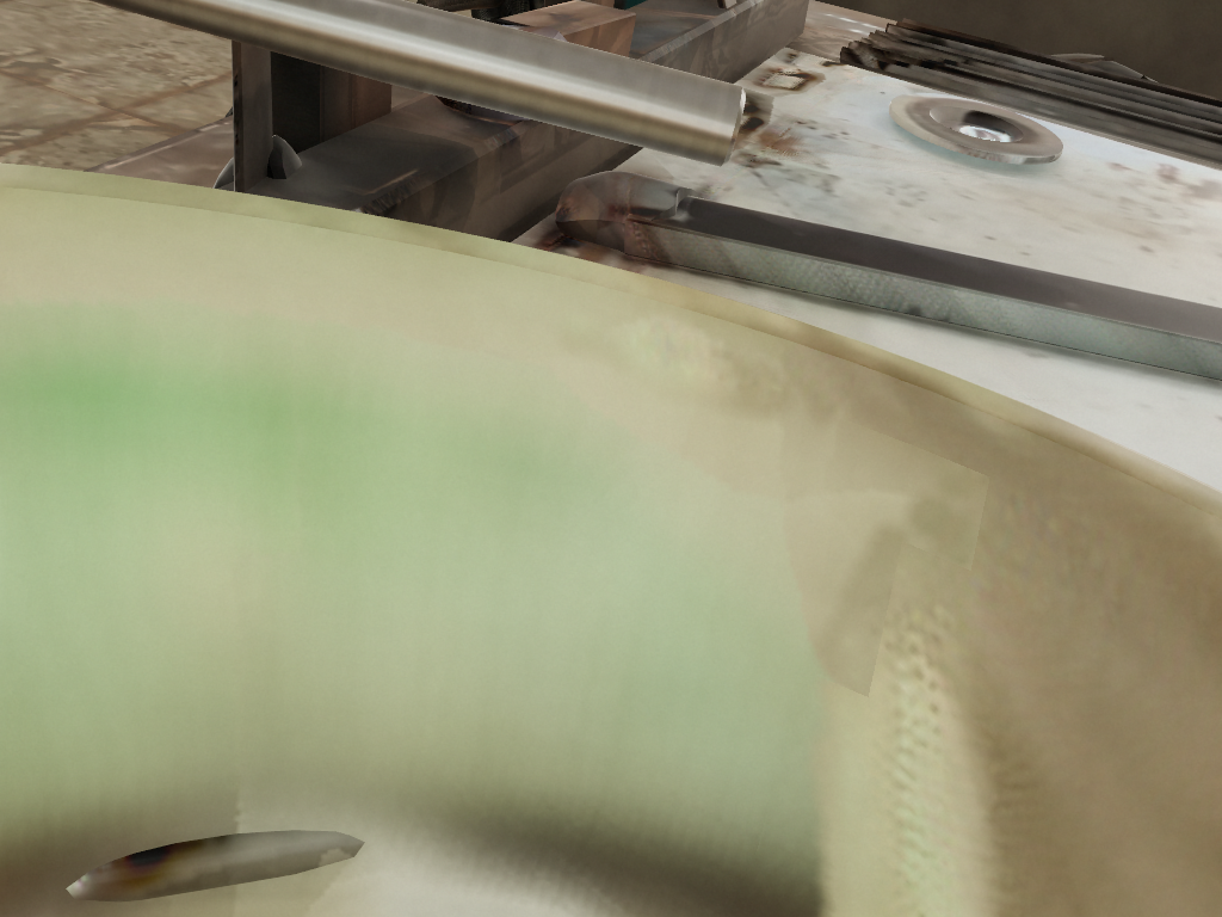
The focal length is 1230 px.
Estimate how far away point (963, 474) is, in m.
0.200
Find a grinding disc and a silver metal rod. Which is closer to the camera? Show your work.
Grinding disc: pixel (1026, 139), depth ≈ 69.1 cm
Silver metal rod: pixel (454, 42), depth ≈ 22.6 cm
Depths: 22.6 < 69.1
Answer: silver metal rod
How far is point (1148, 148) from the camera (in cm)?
81.0
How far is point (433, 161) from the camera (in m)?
0.447
